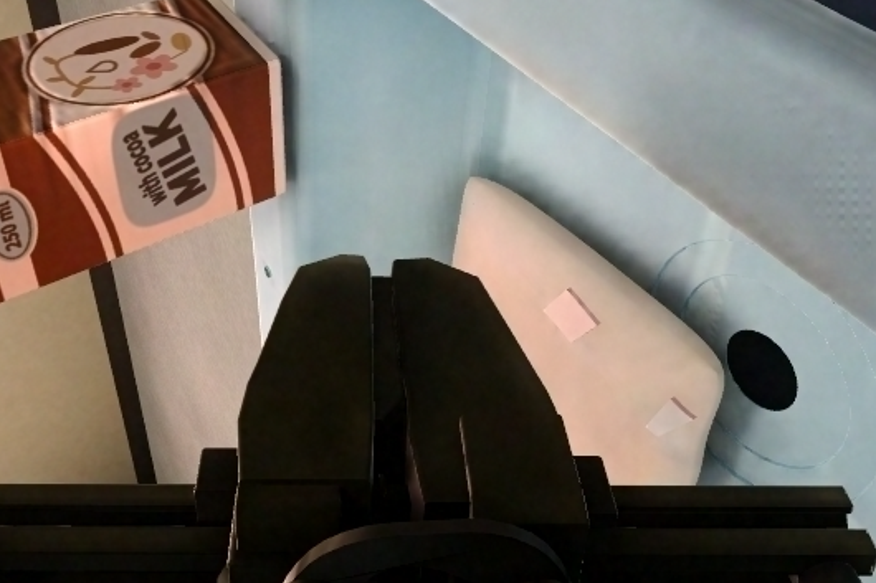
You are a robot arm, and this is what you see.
Report the depth value at pixel (557,185). No need to be exact. Roughly 25 cm from the viewpoint.
How far does pixel (557,185) sit to either side of the jaws? No need to be exact. 4 cm to the right, more or less.
